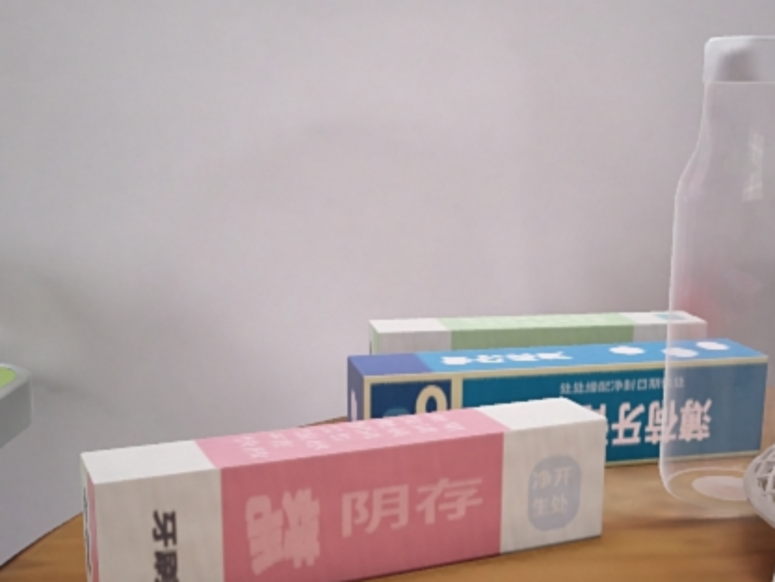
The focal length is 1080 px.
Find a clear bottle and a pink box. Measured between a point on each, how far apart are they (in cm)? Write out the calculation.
Clear bottle: at (768, 93), depth ≈ 45.5 cm
Pink box: at (480, 460), depth ≈ 42.1 cm
Gap across the image ≈ 19.4 cm
Depth gap = 45.5 - 42.1 = 3.4 cm
Straight-line distance = √(gap across the image² + depth gap²) = √(19.4² + 3.4²) = 19.7 cm
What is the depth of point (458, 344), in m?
0.598
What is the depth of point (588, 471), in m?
0.445
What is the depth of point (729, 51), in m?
0.459
